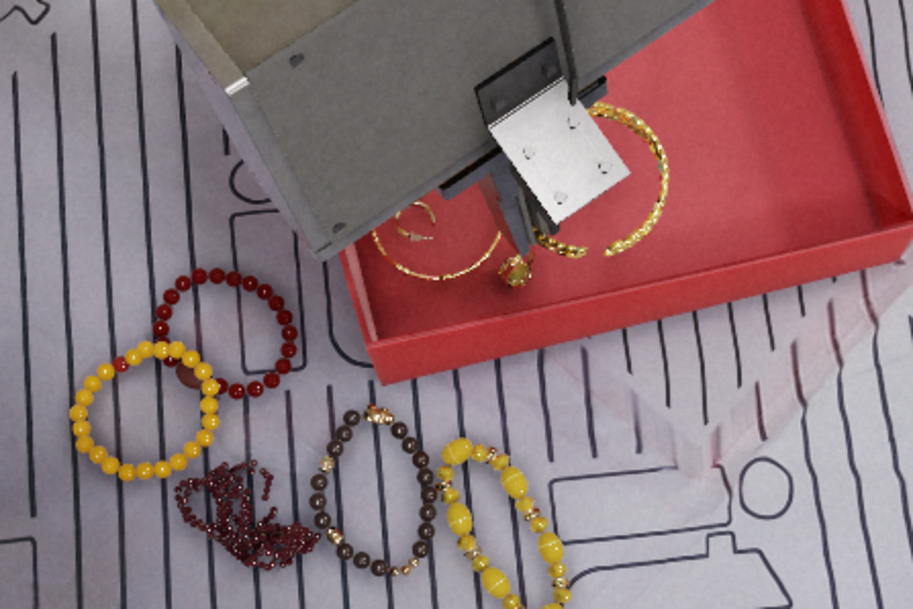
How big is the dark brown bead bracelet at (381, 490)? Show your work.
Physical span ≈ 5.9 cm
Edge pixels: (347, 559), (408, 437)
Span in pixels = √((408 − 347)² + (559 − 437)²) = 136 px
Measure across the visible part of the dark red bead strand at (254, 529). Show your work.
Physical span ≈ 5.6 cm
Edge pixels: (199, 478), (292, 565)
Span in pixels = √((292 − 199)² + (565 − 478)²) = 127 px
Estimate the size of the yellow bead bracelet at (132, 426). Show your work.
Physical span ≈ 6.3 cm
Edge pixels: (96, 463), (200, 359)
Span in pixels = √((200 − 96)² + (463 − 359)²) = 147 px
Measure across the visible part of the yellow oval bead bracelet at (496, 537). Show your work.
Physical span ≈ 3.5 cm
Edge pixels: (465, 555), (536, 516)
Span in pixels = √((536 − 465)² + (555 − 516)²) = 81 px
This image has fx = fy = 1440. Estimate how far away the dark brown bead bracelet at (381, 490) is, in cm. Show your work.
Distance = focal length × physical span / span in pixels = 1440 × 5.9 / 136 = 62.5 cm
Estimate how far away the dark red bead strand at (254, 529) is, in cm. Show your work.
Distance = focal length × physical span / span in pixels = 1440 × 5.6 / 127 = 63.5 cm
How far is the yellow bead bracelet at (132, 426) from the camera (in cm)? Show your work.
Distance = focal length × physical span / span in pixels = 1440 × 6.3 / 147 = 61.7 cm
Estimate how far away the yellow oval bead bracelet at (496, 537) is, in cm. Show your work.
Distance = focal length × physical span / span in pixels = 1440 × 3.5 / 81 = 62.2 cm
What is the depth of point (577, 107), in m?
0.422
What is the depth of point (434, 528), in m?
0.622
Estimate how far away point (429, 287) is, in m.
0.652
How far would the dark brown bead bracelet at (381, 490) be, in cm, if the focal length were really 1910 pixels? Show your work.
Distance = focal length × physical span / span in pixels = 1910 × 5.9 / 136 = 82.9 cm
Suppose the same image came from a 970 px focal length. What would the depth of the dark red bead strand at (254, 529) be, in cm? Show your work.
Distance = focal length × physical span / span in pixels = 970 × 5.6 / 127 = 42.8 cm
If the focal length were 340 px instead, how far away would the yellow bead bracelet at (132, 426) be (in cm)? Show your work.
Distance = focal length × physical span / span in pixels = 340 × 6.3 / 147 = 14.6 cm
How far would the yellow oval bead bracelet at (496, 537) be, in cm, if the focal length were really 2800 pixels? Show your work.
Distance = focal length × physical span / span in pixels = 2800 × 3.5 / 81 = 121.0 cm
